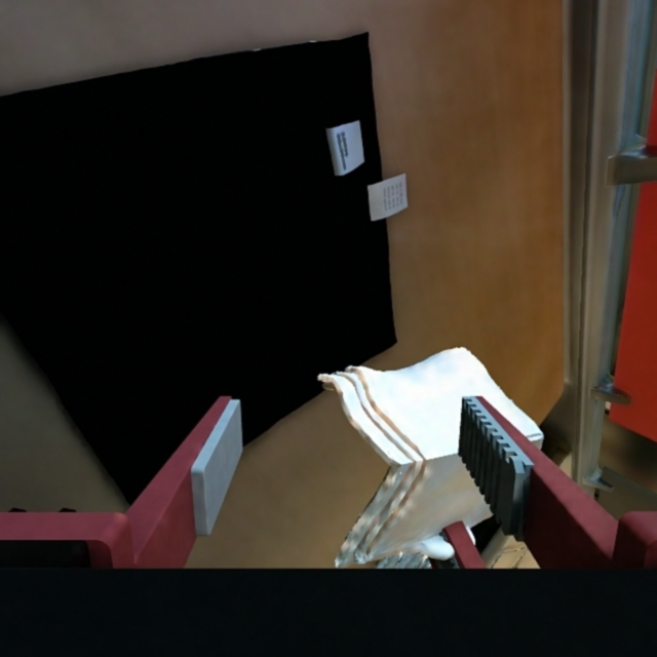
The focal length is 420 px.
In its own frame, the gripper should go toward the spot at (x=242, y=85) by 2.6 inches to the left and 6.2 inches up.
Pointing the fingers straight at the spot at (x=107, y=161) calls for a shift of 5.6 inches to the left and 4.0 inches up.
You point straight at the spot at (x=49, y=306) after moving 7.2 inches to the left and 0.6 inches up.
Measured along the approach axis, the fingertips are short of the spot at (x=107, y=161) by 5.8 inches.
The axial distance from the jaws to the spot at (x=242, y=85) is 7.6 inches.
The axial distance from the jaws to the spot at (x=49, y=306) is 5.4 inches.
